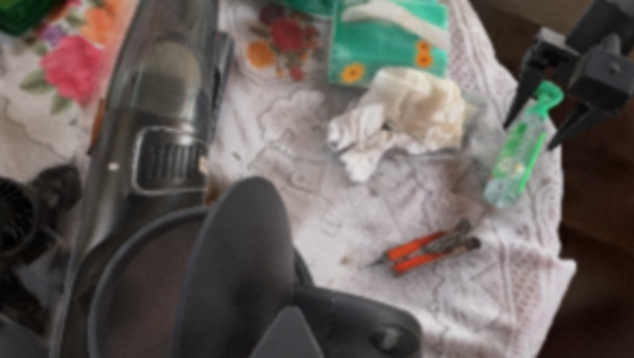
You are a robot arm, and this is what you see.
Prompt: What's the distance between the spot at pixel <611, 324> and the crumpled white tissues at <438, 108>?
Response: 1197 millimeters.

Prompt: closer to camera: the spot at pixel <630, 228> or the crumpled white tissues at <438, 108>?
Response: The crumpled white tissues at <438, 108>.

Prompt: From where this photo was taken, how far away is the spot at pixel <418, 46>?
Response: 489 millimeters.

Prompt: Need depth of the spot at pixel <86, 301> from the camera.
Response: 221 millimeters.

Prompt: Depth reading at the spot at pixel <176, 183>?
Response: 371 millimeters.

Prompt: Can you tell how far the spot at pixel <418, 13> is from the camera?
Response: 507 millimeters.

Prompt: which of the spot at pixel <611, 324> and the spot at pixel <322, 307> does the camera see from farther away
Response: The spot at pixel <611, 324>.

